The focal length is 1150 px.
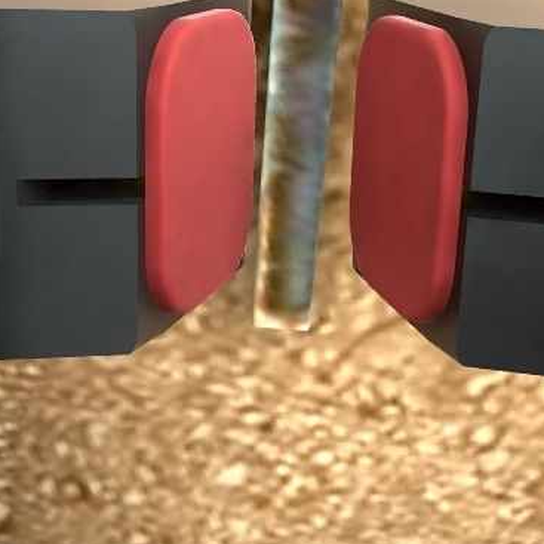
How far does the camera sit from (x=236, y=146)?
144mm

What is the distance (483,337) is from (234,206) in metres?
0.038

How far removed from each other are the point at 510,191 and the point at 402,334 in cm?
11.8

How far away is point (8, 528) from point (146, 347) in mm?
65

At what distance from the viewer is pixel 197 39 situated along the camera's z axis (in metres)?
0.127

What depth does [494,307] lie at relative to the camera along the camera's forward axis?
0.126 m

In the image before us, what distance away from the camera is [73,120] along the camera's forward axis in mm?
119

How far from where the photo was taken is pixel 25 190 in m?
0.122

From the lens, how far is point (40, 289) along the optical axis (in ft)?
0.409

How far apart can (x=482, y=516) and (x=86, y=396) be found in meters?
0.096

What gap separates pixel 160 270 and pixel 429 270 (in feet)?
0.098

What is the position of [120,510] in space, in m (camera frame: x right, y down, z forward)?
(-0.035, 0.056, 0.268)

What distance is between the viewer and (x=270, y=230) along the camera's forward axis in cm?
21.1

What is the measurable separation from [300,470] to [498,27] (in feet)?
0.526

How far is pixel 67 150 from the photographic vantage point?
0.120 m

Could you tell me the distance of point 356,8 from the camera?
0.200 m

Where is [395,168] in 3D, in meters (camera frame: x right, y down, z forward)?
(0.015, -0.012, 0.136)

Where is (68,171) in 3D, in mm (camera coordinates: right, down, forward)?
(-21, -11, 121)
